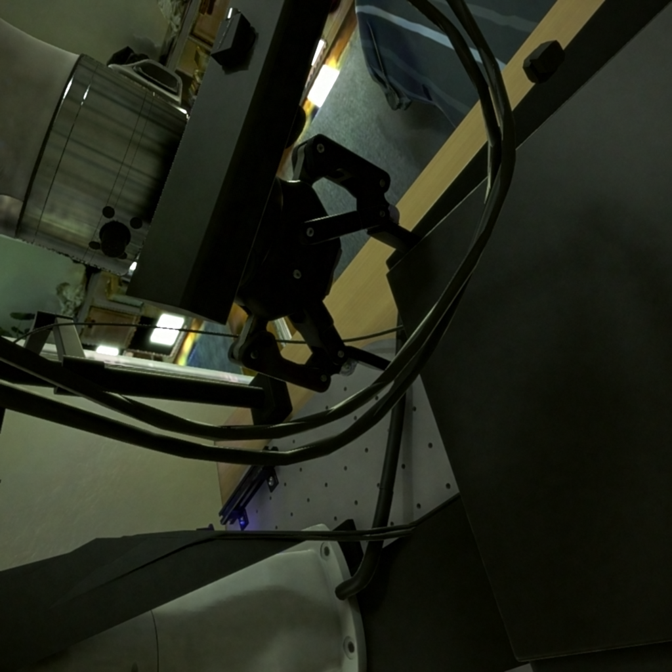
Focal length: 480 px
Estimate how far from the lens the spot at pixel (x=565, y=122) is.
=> The spot at pixel (x=565, y=122) sits about 240 millimetres away.
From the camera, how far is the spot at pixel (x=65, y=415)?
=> 111 millimetres or so.
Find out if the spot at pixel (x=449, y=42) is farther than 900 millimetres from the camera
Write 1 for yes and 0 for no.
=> 1
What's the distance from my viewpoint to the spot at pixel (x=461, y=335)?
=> The depth is 268 millimetres.
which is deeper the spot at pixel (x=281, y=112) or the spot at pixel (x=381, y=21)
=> It's the spot at pixel (x=381, y=21).
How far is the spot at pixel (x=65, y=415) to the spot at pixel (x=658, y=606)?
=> I'd say 207 millimetres.
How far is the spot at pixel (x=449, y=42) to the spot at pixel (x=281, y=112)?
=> Approximately 1460 millimetres.
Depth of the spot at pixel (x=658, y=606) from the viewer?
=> The depth is 174 millimetres.
